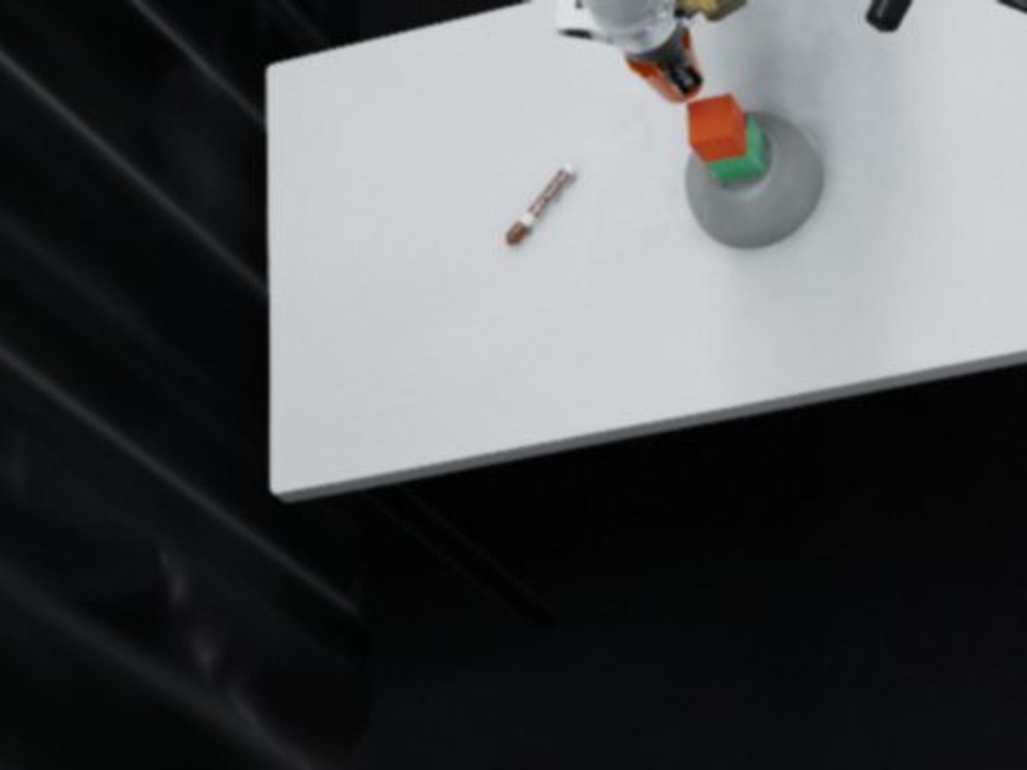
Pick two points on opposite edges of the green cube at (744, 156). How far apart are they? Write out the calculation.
Actual span ≈ 6.9 cm
Opposite edges: (725, 181), (761, 135)
Apparent span = √((761 − 725)² + (181 − 135)²) = 58 px
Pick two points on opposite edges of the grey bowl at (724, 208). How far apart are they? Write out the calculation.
Actual span ≈ 16.9 cm
Opposite edges: (698, 224), (812, 139)
Apparent span = √((812 − 698)² + (224 − 139)²) = 142 px
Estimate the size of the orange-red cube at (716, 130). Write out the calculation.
Actual span ≈ 7.6 cm
Opposite edges: (711, 96), (721, 160)
Apparent span = √((721 − 711)² + (160 − 96)²) = 65 px
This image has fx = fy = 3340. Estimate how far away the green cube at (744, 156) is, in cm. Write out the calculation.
Distance from the camera = focal length × actual span / apparent span = 3340 × 6.9 / 58 = 397.3 cm
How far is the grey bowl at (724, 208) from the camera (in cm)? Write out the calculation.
Distance from the camera = focal length × actual span / apparent span = 3340 × 16.9 / 142 = 397.5 cm
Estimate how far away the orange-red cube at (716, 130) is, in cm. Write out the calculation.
Distance from the camera = focal length × actual span / apparent span = 3340 × 7.6 / 65 = 390.5 cm
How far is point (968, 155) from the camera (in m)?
3.921
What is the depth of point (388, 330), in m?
4.109
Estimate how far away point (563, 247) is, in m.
4.066
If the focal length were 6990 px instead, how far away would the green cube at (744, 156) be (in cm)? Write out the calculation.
Distance from the camera = focal length × actual span / apparent span = 6990 × 6.9 / 58 = 831.6 cm
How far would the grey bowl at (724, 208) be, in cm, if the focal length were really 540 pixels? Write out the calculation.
Distance from the camera = focal length × actual span / apparent span = 540 × 16.9 / 142 = 64.3 cm
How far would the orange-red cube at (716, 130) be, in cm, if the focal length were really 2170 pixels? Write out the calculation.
Distance from the camera = focal length × actual span / apparent span = 2170 × 7.6 / 65 = 253.7 cm
